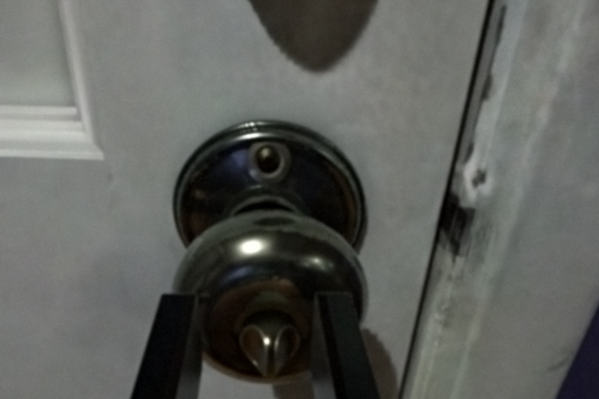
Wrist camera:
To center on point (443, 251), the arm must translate right.
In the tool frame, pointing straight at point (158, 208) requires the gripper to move down.
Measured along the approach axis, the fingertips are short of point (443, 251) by 2.6in.
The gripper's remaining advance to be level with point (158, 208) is 2.8in.
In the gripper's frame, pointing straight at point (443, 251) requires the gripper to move down.
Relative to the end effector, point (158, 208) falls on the left.
